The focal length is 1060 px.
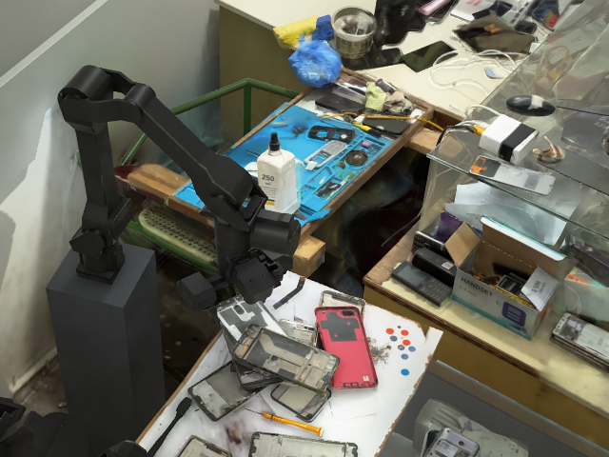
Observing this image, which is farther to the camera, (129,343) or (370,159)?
(370,159)

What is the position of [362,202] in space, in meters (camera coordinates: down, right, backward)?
(-0.071, 0.157, -2.878)

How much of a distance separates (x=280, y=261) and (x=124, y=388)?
0.438 m

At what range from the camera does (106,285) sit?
1.786 m

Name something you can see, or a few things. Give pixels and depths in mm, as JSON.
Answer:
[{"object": "open carton", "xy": [536, 283], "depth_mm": 2122}, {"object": "blue repair mat", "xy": [291, 140], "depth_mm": 2642}, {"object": "red phone back cover", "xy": [355, 350], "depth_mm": 1697}]

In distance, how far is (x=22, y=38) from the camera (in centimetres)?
236.0

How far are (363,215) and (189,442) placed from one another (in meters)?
1.463

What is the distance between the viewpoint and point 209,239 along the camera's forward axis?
272.4 cm

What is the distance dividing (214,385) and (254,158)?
1030 millimetres

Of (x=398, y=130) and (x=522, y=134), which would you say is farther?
(x=398, y=130)

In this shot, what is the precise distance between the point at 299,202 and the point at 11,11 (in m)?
0.760

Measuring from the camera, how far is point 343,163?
2.565 meters

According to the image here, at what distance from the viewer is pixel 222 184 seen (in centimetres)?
153.4

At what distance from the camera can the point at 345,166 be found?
2.556 metres

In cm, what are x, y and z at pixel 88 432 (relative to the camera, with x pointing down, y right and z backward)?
(39.7, -42.1, -205.3)

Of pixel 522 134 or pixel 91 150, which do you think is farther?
pixel 522 134

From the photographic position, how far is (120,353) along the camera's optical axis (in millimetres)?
1843

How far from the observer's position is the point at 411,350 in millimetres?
1715
